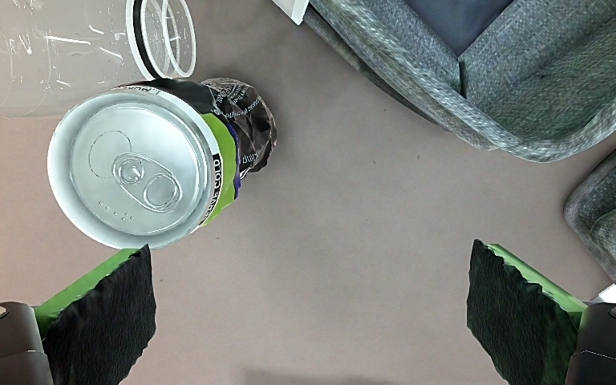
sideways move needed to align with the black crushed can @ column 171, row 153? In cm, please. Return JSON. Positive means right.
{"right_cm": -4.6}
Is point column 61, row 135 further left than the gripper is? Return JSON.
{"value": true}
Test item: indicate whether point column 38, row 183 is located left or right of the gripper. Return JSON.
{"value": "left"}
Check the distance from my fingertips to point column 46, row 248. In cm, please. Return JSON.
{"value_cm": 26.6}
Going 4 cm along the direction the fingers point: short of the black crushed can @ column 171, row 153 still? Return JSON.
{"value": false}
